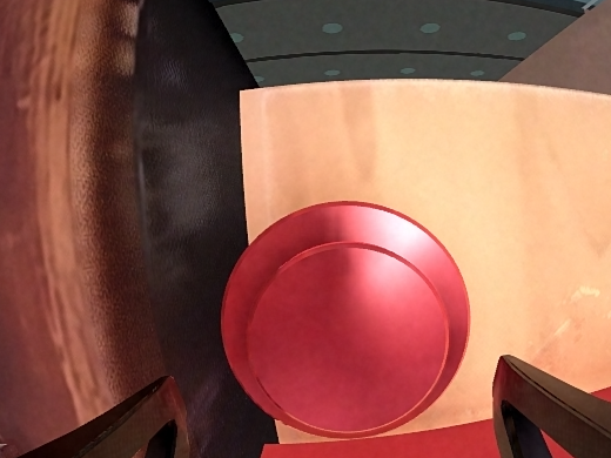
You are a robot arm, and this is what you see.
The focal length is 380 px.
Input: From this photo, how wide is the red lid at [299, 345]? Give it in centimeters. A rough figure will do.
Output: 9 cm
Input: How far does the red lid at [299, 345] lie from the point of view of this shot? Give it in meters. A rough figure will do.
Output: 0.12 m
